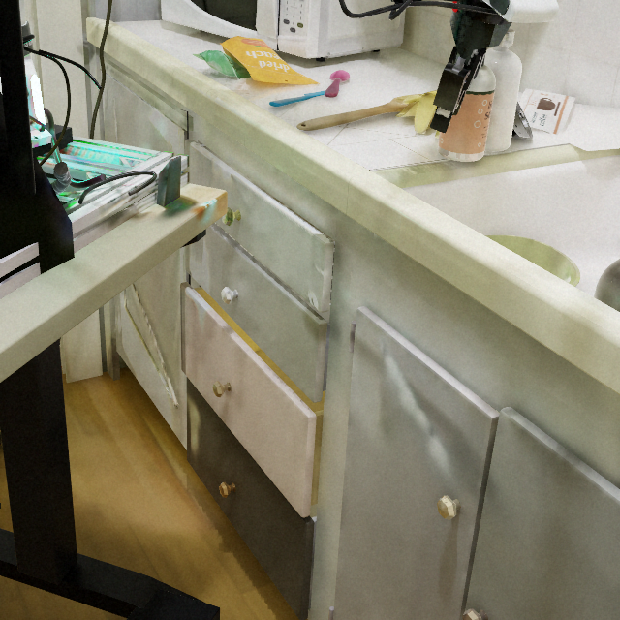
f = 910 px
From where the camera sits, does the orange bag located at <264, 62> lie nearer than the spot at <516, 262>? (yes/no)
no
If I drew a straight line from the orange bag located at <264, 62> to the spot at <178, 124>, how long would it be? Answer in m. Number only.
0.20
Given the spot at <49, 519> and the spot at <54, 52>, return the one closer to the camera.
spot at <49, 519>
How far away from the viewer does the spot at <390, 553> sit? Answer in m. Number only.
1.28
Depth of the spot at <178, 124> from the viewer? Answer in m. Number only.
1.69
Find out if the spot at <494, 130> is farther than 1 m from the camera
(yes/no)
yes
